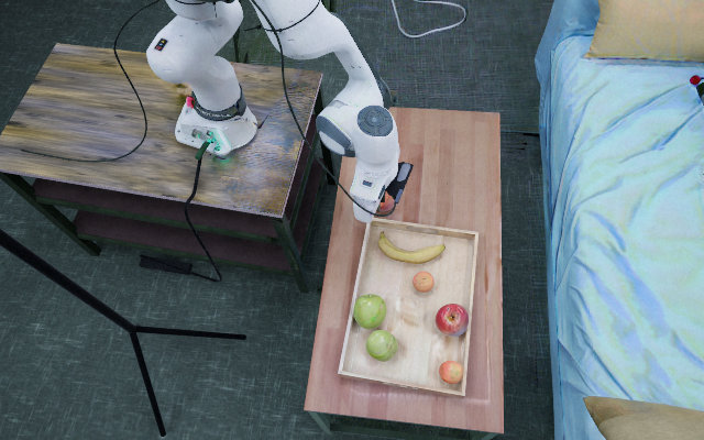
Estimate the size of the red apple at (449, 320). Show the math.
Real span ≈ 7.7 cm
Opposite edges: (434, 320), (468, 320)
Span in the image = 468 − 434 = 34 px
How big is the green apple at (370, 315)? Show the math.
Real span ≈ 8.3 cm
Opposite edges: (370, 293), (370, 328)
Span in the image = 328 − 293 = 35 px
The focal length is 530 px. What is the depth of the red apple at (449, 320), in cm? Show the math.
Distance from the camera = focal length × real span ÷ span in the image = 530 × 7.7 ÷ 34 = 120.0 cm
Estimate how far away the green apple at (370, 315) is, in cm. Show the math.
Distance from the camera = focal length × real span ÷ span in the image = 530 × 8.3 ÷ 35 = 125.7 cm
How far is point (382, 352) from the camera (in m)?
1.212
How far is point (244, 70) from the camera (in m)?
1.596
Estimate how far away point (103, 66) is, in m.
1.622
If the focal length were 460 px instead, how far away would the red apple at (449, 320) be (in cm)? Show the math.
Distance from the camera = focal length × real span ÷ span in the image = 460 × 7.7 ÷ 34 = 104.2 cm
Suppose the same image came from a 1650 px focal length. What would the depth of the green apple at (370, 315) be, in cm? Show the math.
Distance from the camera = focal length × real span ÷ span in the image = 1650 × 8.3 ÷ 35 = 391.3 cm
